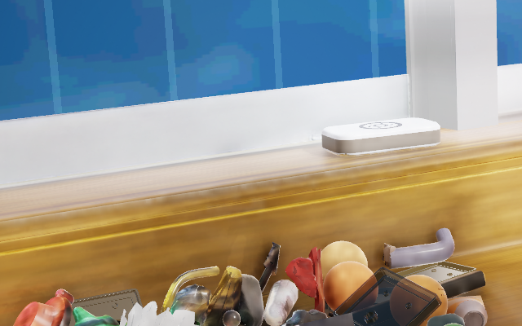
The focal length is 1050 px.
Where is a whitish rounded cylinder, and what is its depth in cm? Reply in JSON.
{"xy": [276, 311], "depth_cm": 72.3}
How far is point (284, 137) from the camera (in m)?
0.920
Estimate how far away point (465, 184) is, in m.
0.870
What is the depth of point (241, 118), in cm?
89.9
